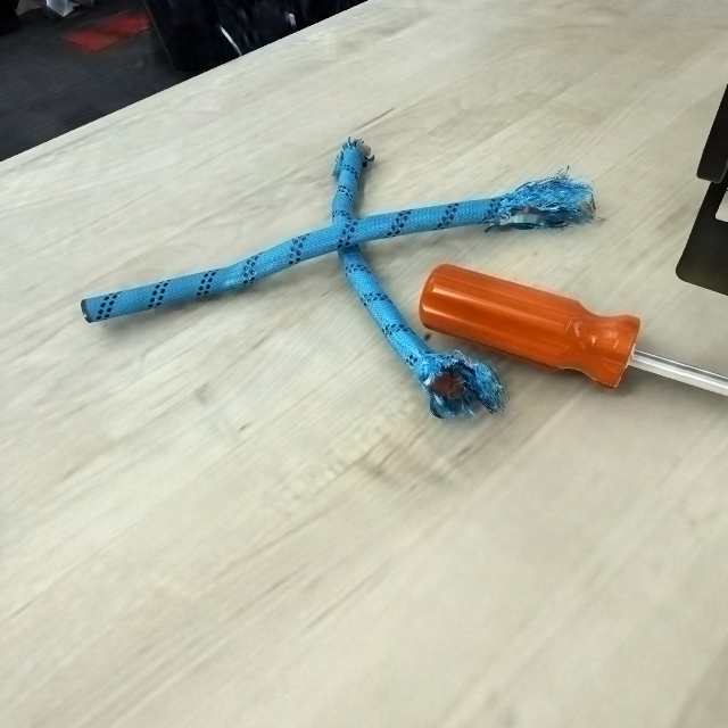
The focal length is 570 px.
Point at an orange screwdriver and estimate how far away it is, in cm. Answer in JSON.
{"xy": [547, 339], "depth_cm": 22.3}
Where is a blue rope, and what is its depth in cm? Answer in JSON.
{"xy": [419, 354], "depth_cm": 23.5}
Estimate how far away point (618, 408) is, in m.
0.23
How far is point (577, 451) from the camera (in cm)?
21.5
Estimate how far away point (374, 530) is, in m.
0.20
